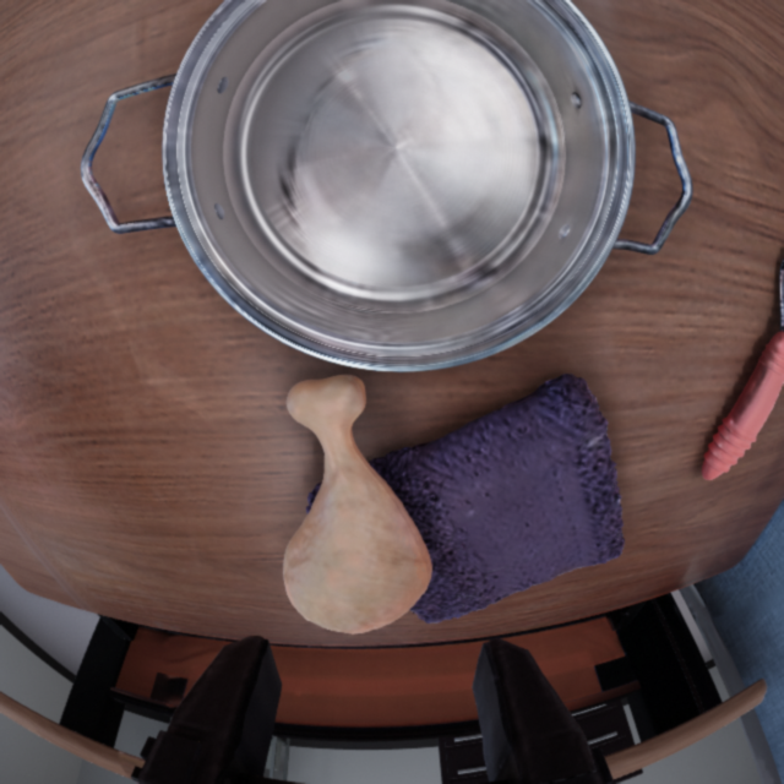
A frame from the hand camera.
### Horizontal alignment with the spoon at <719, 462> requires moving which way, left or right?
Right for the spoon at <719, 462>.

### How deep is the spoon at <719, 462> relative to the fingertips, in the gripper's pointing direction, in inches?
Roughly 2.2 inches.

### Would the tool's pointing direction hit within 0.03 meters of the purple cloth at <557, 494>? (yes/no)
No

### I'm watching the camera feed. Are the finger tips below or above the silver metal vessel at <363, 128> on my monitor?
In the camera image, the finger tips are below the silver metal vessel at <363, 128>.

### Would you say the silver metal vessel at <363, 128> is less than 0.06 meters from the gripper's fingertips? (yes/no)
No

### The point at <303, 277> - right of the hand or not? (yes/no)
No

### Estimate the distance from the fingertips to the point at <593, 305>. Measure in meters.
0.125 meters away.

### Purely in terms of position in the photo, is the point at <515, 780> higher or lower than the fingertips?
In the photo, the point at <515, 780> appears lower than the fingertips.

